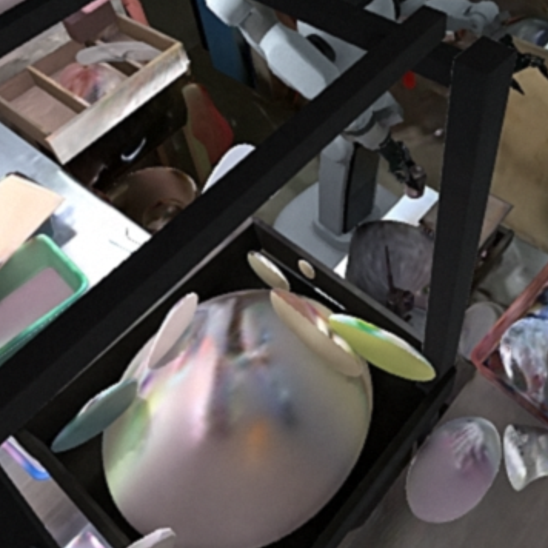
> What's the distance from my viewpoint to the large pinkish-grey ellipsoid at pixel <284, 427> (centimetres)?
111.6 centimeters
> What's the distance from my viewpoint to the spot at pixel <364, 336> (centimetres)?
110.1 centimeters
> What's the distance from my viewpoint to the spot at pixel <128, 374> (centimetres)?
124.0 centimeters
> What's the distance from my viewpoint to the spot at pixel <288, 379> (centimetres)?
116.2 centimeters
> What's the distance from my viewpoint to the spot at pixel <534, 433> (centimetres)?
125.6 centimeters
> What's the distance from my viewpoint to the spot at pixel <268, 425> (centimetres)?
111.8 centimeters
